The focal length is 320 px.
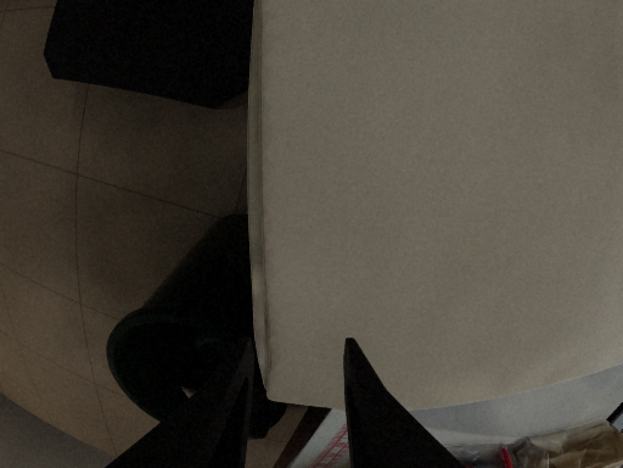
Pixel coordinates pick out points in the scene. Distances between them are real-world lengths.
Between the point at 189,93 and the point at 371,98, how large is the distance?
60.1 cm

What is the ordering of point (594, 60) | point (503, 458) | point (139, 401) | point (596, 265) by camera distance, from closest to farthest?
point (594, 60) → point (596, 265) → point (503, 458) → point (139, 401)

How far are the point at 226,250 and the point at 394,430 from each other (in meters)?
0.665

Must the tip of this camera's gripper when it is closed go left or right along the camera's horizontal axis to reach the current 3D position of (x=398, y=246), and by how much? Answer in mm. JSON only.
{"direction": "right", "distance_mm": 47}

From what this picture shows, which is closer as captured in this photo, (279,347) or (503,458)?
(279,347)

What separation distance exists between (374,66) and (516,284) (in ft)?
0.479

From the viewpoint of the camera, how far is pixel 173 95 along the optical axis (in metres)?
0.595

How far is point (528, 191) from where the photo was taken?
13.9 cm

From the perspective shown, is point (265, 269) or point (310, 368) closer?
point (265, 269)

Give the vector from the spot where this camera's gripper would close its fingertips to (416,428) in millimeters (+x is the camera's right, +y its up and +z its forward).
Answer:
(30, -3, -53)

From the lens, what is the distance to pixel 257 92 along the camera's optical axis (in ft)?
0.419

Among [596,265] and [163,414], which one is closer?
[596,265]

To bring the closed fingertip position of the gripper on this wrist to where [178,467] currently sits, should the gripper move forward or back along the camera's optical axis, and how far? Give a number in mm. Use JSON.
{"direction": "back", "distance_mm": 66}

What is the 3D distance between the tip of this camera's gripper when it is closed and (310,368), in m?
0.080

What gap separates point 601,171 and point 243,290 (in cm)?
56.2

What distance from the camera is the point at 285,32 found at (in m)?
0.114

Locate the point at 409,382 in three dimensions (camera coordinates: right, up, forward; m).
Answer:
(0.066, -0.099, 0.190)

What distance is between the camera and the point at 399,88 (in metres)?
0.122

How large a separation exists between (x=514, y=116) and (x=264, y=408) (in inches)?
18.94

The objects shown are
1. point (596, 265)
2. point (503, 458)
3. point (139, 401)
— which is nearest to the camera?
point (596, 265)

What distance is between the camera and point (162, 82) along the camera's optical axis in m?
0.581

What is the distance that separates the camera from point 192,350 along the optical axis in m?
0.743

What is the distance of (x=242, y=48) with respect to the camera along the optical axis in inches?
22.11

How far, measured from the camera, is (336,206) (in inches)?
5.64

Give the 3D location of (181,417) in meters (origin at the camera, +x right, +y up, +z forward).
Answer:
(-0.032, -0.045, 0.065)

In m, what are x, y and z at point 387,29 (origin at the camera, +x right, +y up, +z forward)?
(0.032, 0.086, 0.112)
